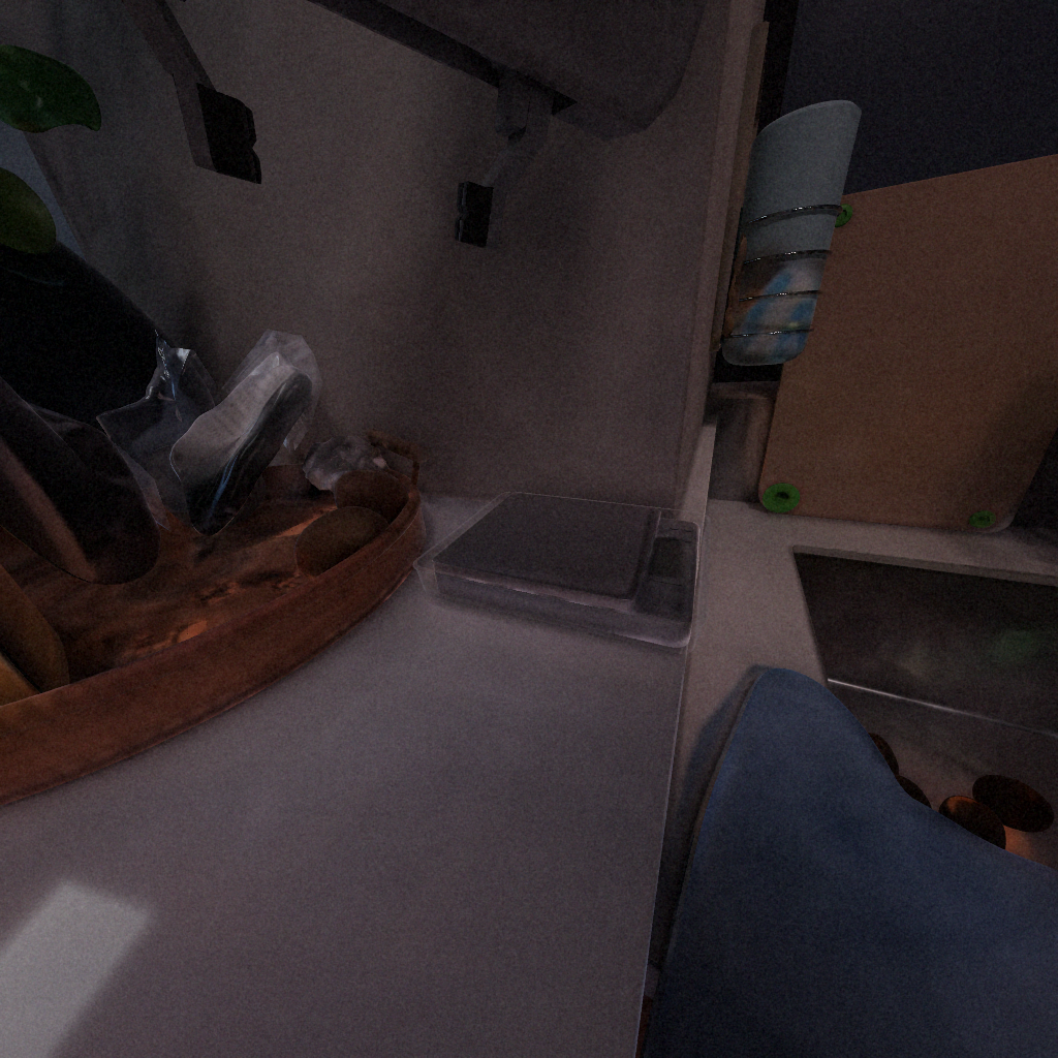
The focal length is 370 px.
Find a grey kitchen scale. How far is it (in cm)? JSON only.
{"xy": [503, 570], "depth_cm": 17.4}
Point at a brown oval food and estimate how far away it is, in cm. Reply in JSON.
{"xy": [1015, 812], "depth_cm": 35.2}
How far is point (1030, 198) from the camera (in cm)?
37.1
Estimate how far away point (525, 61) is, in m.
0.11
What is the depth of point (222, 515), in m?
0.22
